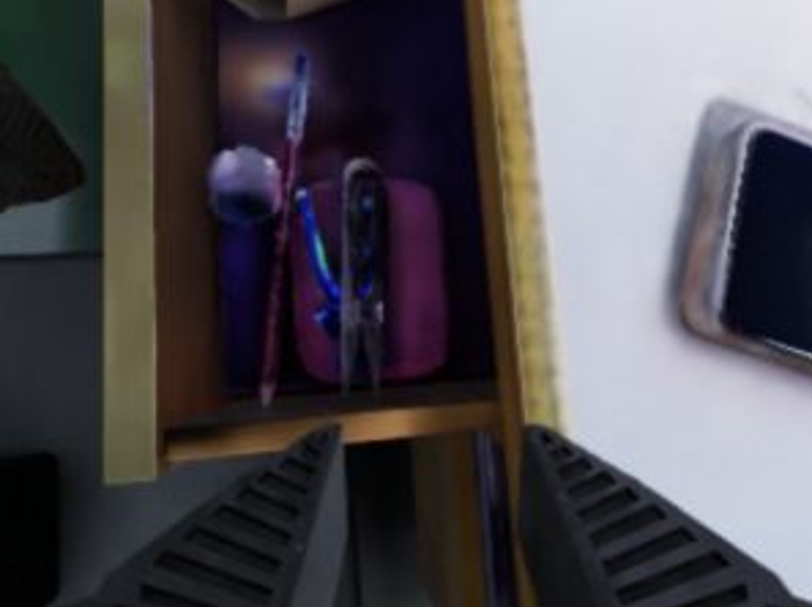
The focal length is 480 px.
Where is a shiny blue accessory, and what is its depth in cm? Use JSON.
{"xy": [323, 324], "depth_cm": 22.9}
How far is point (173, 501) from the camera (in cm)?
51.5
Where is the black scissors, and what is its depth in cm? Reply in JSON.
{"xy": [348, 356], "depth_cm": 21.6}
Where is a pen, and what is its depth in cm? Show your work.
Location: (269, 334)
Endpoints: (265, 404), (303, 54)
Span in pixels = sqrt((303 - 265)**2 + (404 - 54)**2) = 352 px
Real span ~ 19.7 cm
Depth = focal length * real span / span in pixels = 480 * 19.7 / 352 = 26.9 cm
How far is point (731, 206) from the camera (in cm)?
15.2
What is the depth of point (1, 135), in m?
0.188
